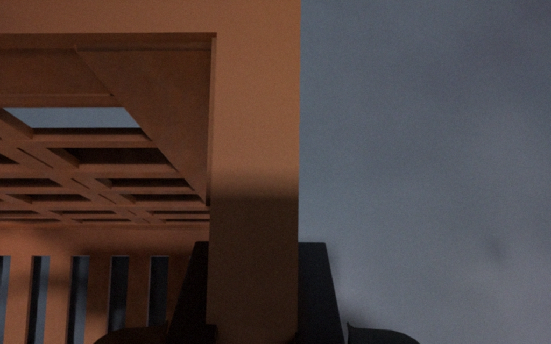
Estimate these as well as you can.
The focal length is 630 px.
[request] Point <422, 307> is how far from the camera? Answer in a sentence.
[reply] I'd say 0.387 meters.
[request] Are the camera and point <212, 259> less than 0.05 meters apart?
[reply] no
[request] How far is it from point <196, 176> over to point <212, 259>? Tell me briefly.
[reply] Roughly 0.115 meters in a straight line.
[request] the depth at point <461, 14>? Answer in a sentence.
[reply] The depth is 0.430 meters.
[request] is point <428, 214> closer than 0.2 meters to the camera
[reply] no
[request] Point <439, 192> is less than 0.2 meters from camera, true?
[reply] no
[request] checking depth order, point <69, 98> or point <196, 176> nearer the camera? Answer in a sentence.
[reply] Point <69, 98> is closer to the camera.
